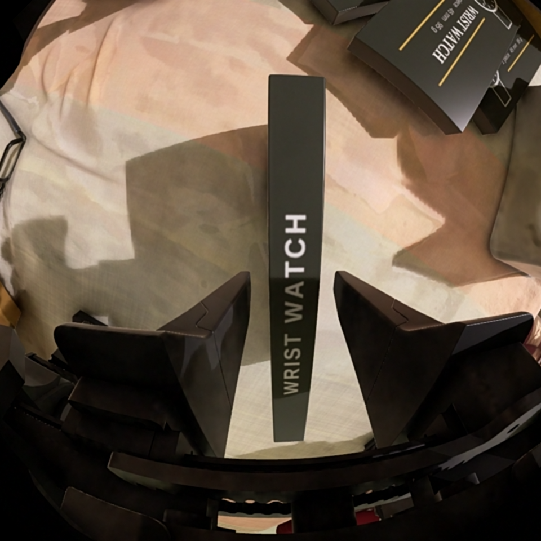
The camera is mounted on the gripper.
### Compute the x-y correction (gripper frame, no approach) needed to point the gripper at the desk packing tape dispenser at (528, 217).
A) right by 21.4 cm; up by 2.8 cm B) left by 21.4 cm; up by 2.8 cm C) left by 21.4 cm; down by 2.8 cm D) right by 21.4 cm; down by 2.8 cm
A) right by 21.4 cm; up by 2.8 cm

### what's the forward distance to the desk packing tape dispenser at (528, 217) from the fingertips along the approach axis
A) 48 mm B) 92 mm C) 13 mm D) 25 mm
A) 48 mm

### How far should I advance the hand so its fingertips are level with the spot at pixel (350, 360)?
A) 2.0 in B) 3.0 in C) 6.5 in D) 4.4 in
B) 3.0 in

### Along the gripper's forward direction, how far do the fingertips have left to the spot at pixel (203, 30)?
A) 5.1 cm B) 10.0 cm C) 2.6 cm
B) 10.0 cm

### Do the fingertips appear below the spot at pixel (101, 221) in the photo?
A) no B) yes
B) yes

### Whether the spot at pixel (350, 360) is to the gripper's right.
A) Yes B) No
A) Yes

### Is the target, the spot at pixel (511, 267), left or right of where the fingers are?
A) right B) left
A) right

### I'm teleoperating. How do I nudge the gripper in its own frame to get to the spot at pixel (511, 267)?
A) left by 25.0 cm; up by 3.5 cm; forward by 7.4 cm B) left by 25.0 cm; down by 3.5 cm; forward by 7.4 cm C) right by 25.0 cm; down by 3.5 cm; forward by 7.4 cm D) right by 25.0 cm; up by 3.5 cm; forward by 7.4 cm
C) right by 25.0 cm; down by 3.5 cm; forward by 7.4 cm

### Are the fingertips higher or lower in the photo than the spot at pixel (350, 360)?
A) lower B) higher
B) higher

